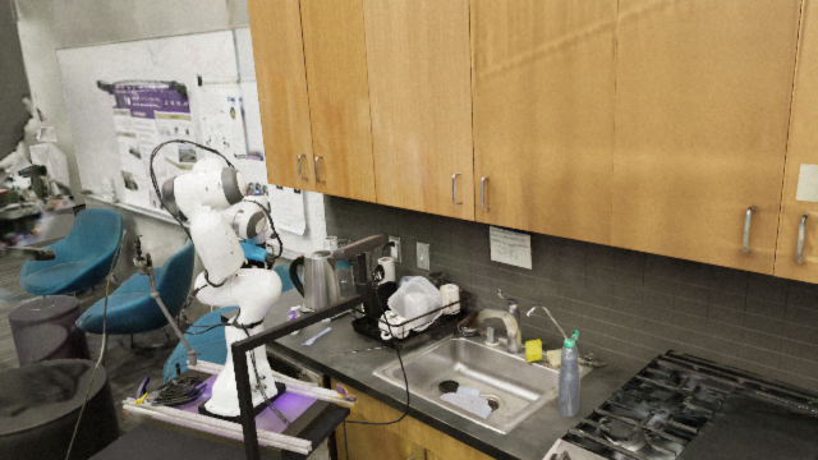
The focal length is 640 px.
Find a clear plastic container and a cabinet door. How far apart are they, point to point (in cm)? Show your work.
Clear plastic container: pixel (421, 297), depth: about 232.7 cm
Cabinet door: pixel (341, 26), depth: about 223.1 cm
Difference in the image plane: about 99.0 cm
Depth difference = 232.7 - 223.1 = 9.6 cm
Straight-line distance = sqrt(difference in the image plane^2 + depth difference^2) = sqrt(99.0^2 + 9.6^2) = 99.5 cm
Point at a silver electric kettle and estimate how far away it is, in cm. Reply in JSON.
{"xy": [324, 288], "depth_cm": 264.1}
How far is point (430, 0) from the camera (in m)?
1.930
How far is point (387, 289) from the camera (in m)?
2.484
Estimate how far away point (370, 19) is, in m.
2.127
